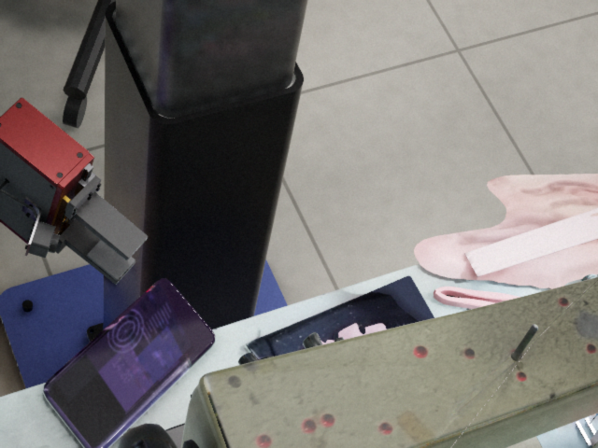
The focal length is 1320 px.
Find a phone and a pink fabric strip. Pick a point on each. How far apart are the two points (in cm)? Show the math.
Phone: at (154, 362), depth ≈ 116.5 cm
Pink fabric strip: at (540, 244), depth ≈ 127.1 cm
Gap across the image ≈ 37.5 cm
Depth gap = 127.1 − 116.5 = 10.6 cm
Total distance = √(gap across the image² + depth gap²) = √(37.5² + 10.6²) = 39.0 cm
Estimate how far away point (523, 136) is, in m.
2.335
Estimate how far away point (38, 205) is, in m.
1.170
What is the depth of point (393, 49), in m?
2.403
